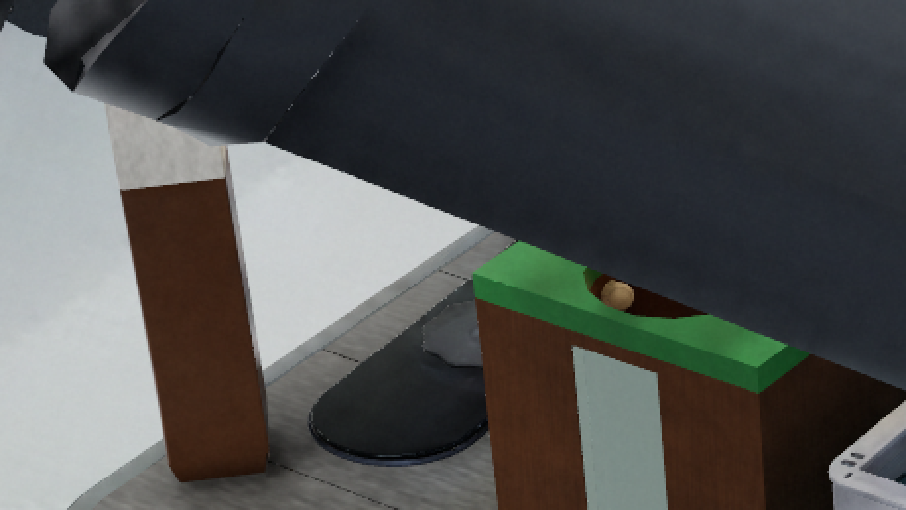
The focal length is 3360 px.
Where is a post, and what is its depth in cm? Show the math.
Location: (170, 255)
Edge pixels: (138, 297), (248, 277)
Size in pixels = sqrt((248 - 138)^2 + (297 - 277)^2) = 112 px
Actual size: about 4.5 cm
Distance = focal length * actual size / size in pixels = 3360 * 4.5 / 112 = 135.0 cm
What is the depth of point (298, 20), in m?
0.469
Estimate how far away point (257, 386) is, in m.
1.371
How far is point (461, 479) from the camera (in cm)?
138.5
